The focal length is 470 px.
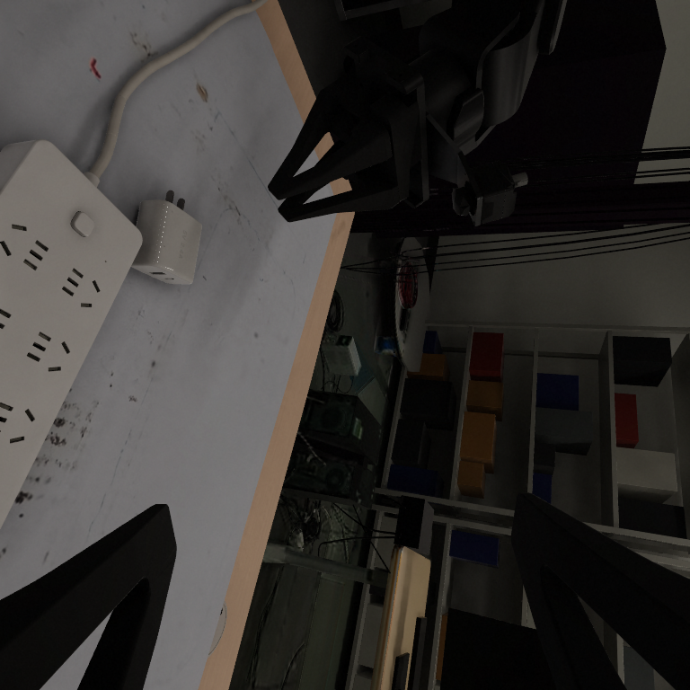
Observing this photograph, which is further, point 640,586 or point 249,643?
point 249,643

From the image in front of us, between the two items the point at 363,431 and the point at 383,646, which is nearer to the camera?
the point at 383,646

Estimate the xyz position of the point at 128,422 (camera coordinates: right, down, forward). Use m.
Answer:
(-0.163, 0.059, 0.351)

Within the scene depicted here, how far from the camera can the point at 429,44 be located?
31.6 centimetres

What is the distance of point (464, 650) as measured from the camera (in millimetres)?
1396

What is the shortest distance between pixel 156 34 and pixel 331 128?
0.565 feet

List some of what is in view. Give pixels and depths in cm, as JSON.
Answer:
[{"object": "white usb wall charger", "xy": [162, 255], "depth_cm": 33.5}]

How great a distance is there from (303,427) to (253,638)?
0.816 metres

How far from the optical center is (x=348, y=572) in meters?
1.663

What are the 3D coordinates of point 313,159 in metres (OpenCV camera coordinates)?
(-0.042, -0.246, 0.618)

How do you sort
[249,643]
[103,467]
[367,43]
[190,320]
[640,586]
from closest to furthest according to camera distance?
1. [640,586]
2. [367,43]
3. [103,467]
4. [190,320]
5. [249,643]

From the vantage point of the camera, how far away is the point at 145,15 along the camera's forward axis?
1.145 ft

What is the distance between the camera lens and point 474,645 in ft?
4.574

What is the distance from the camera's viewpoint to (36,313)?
256 mm

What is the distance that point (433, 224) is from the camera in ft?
4.642

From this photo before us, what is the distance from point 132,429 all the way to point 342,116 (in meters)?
0.272

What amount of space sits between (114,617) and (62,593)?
0.094 ft

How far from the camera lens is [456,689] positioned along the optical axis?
1358 millimetres
